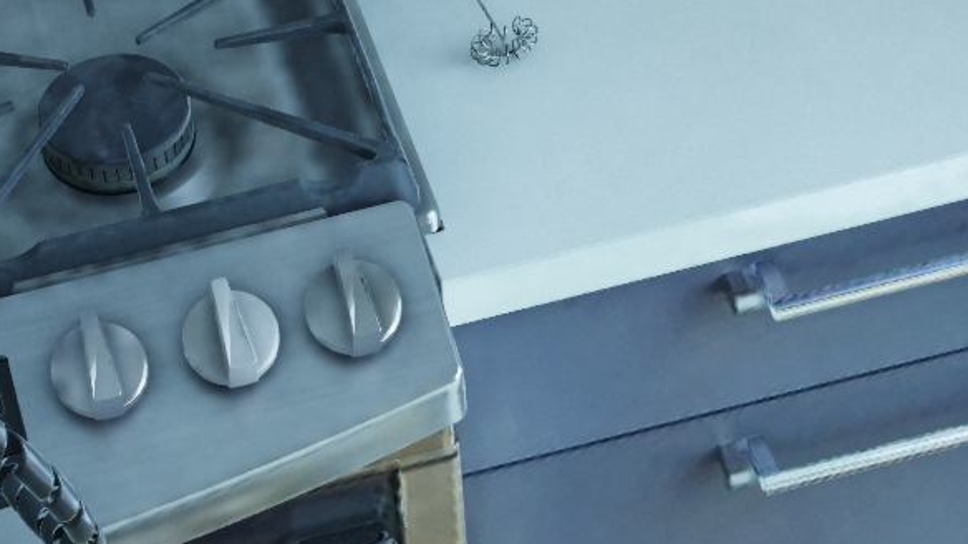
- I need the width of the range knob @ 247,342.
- 0.05 metres
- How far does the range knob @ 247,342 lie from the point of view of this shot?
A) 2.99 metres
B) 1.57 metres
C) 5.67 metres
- B) 1.57 metres
